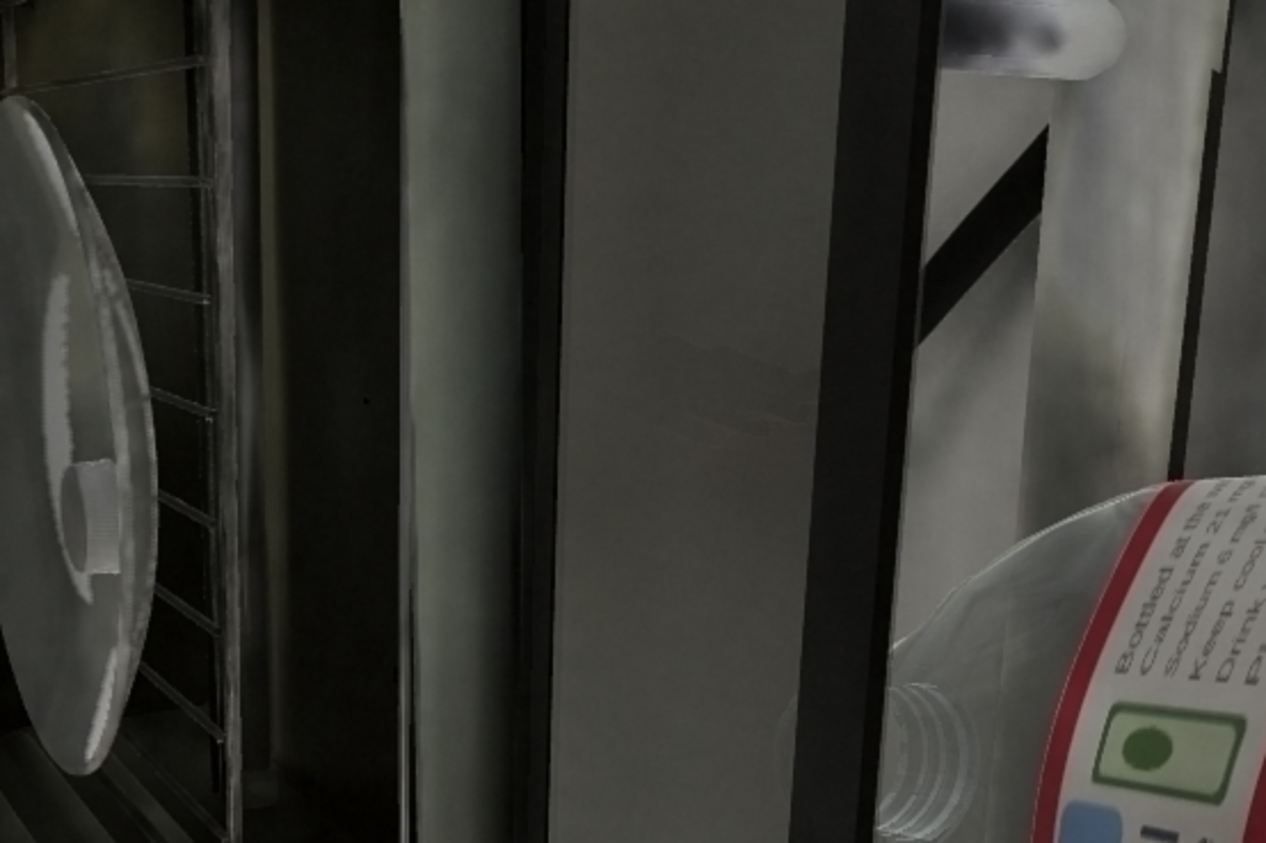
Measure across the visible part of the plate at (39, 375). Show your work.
Actual size ≈ 15.8 cm
Opposite edges: (28, 98), (95, 769)
Size in the image = √((95 − 28)² + (769 − 98)²) = 674 px
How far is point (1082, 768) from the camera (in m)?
0.20
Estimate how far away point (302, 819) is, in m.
0.47
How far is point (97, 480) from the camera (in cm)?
40.7
